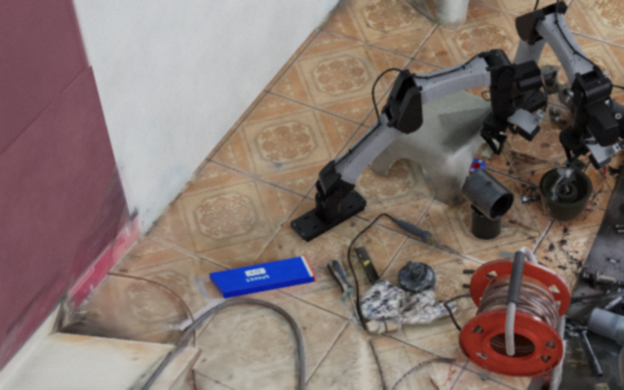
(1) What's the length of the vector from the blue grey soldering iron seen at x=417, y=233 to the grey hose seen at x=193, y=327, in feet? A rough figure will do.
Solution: approximately 2 ft
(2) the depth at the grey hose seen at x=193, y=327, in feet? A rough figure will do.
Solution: approximately 11 ft
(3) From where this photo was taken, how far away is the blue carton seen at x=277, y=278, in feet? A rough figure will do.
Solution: approximately 11 ft
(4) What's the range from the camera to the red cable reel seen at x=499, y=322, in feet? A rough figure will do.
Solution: approximately 10 ft
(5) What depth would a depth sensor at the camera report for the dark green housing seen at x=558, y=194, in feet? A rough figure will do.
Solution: approximately 11 ft
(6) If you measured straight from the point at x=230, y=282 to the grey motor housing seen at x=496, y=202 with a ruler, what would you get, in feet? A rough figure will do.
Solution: approximately 2 ft
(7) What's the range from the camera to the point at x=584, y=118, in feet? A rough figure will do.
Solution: approximately 11 ft
